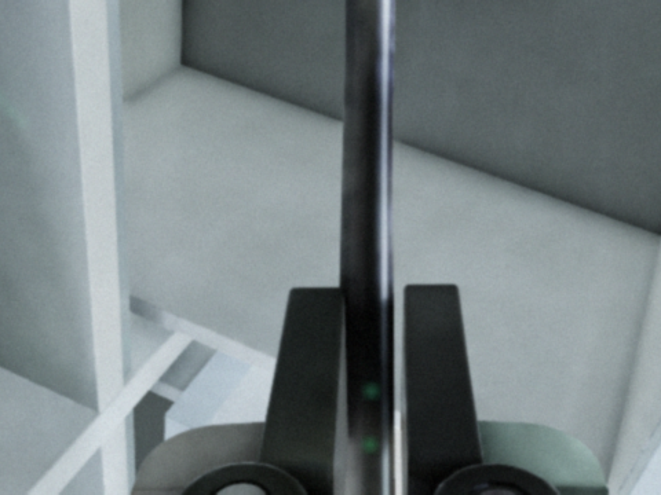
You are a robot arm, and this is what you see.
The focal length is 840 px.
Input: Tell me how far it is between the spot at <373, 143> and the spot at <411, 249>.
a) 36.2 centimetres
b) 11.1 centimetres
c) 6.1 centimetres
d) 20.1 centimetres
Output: a)
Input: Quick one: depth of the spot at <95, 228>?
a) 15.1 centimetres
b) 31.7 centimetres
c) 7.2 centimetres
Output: b)
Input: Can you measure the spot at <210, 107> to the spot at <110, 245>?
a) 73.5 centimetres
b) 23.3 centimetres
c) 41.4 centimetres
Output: b)
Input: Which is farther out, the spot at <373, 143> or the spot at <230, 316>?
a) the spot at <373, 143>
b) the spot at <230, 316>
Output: b)
